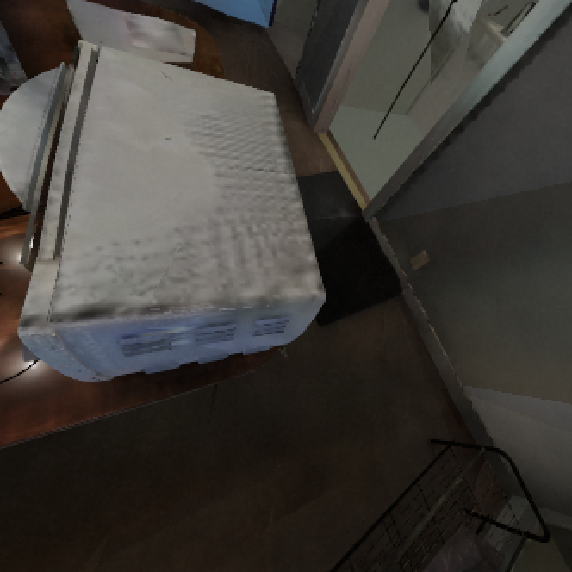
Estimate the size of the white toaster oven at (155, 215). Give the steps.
Physical size ≈ 37.1 cm
Edge pixels: (129, 53), (180, 365)
Size in the image = √((180 - 129)² + (365 - 53)²) = 316 px
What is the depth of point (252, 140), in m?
0.34
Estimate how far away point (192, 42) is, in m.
0.69
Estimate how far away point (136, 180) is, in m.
0.25
